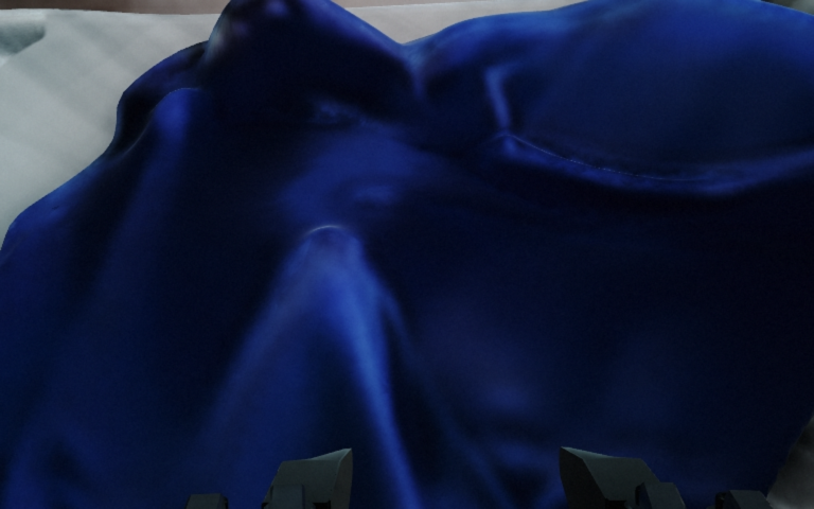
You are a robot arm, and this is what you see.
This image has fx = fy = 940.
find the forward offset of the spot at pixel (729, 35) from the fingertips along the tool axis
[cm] 13.5 centimetres
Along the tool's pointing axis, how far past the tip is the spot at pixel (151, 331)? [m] 0.076 metres
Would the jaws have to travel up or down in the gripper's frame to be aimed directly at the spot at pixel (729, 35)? Up
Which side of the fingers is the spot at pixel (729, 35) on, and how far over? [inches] 4.3 inches to the right
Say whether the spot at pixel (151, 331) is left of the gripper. Yep
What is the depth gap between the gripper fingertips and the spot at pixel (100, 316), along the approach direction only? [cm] 8.9 centimetres
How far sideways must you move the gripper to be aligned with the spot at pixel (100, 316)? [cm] 11.8 centimetres to the left
